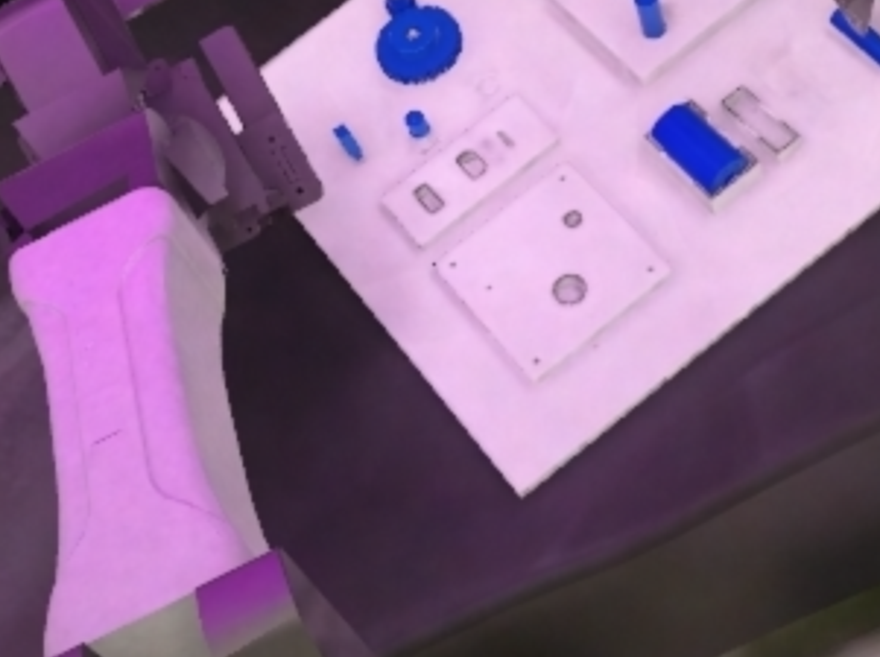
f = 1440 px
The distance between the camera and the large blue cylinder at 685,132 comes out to 35 inches.
